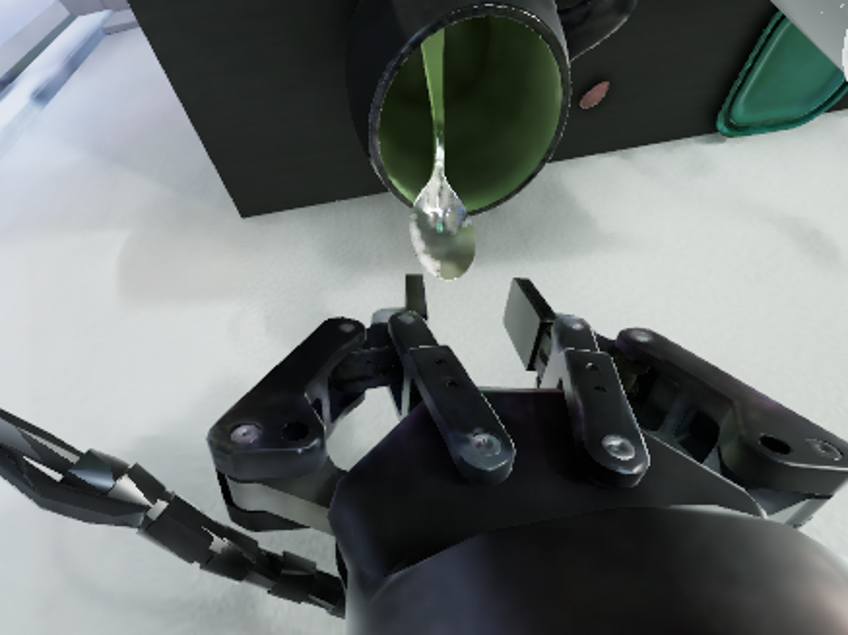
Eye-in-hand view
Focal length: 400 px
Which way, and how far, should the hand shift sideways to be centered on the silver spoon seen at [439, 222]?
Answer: 0.6 cm to the left
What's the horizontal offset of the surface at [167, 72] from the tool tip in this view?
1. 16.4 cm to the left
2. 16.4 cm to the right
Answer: 1
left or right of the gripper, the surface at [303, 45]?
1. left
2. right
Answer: 1
